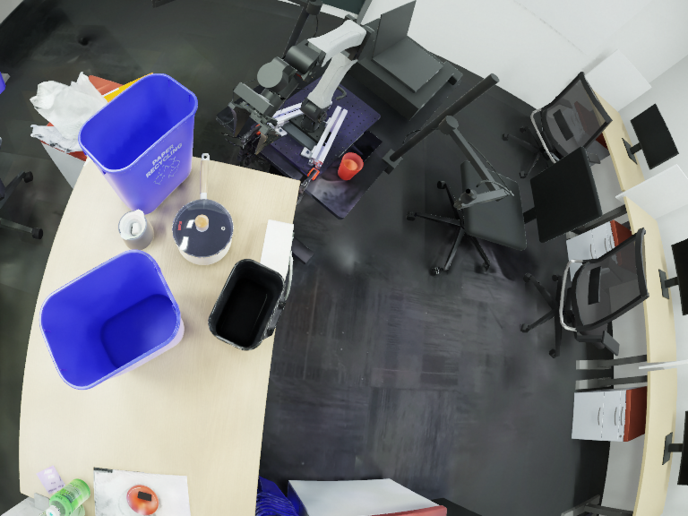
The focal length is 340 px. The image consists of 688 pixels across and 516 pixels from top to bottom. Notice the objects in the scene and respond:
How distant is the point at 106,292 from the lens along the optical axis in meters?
0.643

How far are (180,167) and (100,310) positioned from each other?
0.442 metres

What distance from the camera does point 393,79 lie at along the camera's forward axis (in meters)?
1.312

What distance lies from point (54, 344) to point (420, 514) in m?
1.327

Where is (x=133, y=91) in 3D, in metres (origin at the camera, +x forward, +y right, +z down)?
(0.682, -0.536, -0.422)

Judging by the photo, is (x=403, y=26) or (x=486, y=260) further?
(x=486, y=260)

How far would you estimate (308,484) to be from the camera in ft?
4.529

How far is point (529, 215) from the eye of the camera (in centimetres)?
184.9

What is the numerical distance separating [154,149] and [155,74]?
0.753ft

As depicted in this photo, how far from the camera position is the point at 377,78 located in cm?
129.3

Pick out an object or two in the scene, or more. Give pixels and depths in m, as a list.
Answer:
- white bag (73, 109): 0.851 m
- blue paper recycling bin (150, 159): 0.684 m
- glass pot lid (196, 237): 0.831 m
- black nested bin (236, 306): 0.861 m
- white cup insert (133, 218): 0.816 m

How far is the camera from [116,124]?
27.68 inches

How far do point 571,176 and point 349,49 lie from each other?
4.583ft

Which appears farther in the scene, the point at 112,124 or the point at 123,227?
the point at 123,227

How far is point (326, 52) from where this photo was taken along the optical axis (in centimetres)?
69.1

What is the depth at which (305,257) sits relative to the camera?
1779 millimetres

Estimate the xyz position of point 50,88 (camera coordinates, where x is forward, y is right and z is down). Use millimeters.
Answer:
(761, -1007, -583)

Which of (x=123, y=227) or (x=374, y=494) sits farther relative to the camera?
(x=374, y=494)
